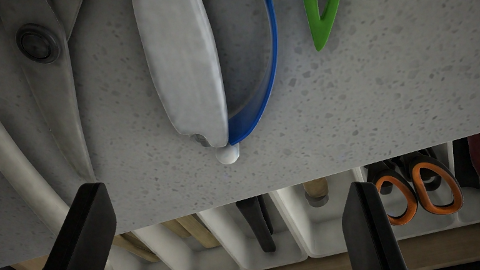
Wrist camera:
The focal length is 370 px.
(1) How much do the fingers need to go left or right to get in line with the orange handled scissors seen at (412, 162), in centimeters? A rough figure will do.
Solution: 18 right
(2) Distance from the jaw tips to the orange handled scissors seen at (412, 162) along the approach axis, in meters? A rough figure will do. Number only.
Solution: 0.19
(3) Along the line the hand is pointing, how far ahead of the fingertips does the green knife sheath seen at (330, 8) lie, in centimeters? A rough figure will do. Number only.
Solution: 7
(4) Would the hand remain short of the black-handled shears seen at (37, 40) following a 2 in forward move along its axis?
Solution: yes
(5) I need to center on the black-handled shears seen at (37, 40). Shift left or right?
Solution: left
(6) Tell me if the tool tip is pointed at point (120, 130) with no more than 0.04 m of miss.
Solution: no
